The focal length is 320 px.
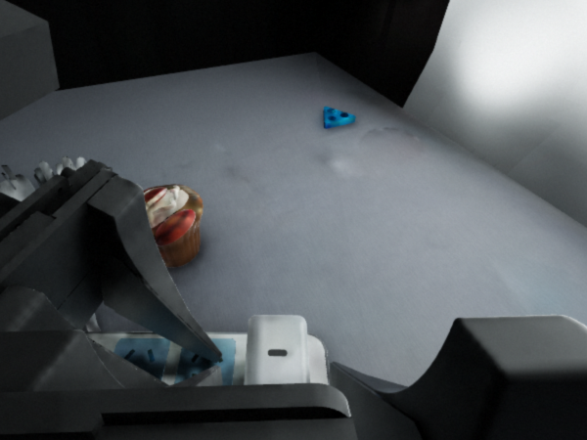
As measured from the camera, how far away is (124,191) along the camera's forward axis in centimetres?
12.6

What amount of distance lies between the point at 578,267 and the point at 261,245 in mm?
291

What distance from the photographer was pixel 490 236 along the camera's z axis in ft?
1.077

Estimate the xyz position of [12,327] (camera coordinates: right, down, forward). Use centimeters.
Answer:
(-8.0, 3.0, 8.7)

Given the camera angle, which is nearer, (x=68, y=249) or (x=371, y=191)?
(x=68, y=249)

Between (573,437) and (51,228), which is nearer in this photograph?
(573,437)

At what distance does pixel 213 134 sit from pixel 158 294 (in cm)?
32.1

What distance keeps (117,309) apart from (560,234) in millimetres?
402

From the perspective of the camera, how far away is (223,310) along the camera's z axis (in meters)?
0.255

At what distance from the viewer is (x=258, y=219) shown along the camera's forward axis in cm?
32.6

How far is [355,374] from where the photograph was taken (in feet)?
0.389

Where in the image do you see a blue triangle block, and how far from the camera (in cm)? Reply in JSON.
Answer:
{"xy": [346, 118], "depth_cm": 46.0}

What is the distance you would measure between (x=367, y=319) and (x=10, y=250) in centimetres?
23.0

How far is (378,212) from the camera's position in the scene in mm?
342

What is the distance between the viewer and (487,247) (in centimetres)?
31.7

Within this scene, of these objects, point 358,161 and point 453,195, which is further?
point 358,161

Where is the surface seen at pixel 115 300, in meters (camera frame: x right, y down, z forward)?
(-0.101, 0.045, 0.176)

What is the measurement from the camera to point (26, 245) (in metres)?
0.100
